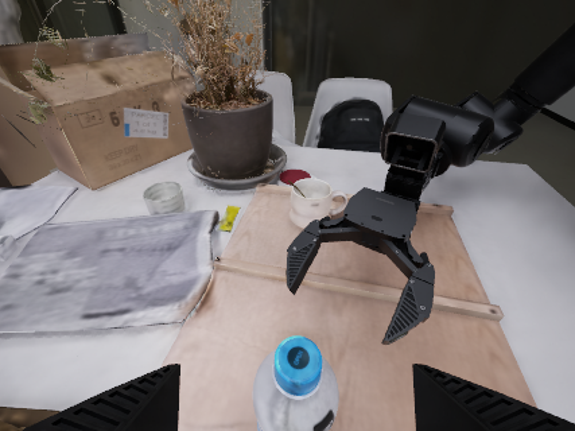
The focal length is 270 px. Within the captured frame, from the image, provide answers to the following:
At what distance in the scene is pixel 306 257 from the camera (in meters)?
0.333

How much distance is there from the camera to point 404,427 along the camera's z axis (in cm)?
31.3

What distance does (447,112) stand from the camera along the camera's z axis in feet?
1.289

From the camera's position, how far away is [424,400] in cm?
9.7

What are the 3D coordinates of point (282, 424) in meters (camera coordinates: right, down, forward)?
(-0.003, 0.132, 0.173)

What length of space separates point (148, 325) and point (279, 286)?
0.673 ft

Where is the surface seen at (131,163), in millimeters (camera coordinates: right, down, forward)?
(-440, -147, 754)

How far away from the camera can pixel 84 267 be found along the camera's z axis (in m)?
0.478

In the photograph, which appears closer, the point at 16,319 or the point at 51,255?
the point at 16,319

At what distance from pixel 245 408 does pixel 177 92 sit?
0.807 metres

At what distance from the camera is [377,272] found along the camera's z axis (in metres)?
0.494

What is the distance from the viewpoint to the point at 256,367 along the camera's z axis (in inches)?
14.13

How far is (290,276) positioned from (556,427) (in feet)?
0.864

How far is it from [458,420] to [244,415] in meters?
0.310

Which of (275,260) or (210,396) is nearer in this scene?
(210,396)

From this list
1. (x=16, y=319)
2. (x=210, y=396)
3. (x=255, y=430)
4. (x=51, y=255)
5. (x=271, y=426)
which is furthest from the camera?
(x=51, y=255)

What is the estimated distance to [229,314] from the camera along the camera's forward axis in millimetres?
419
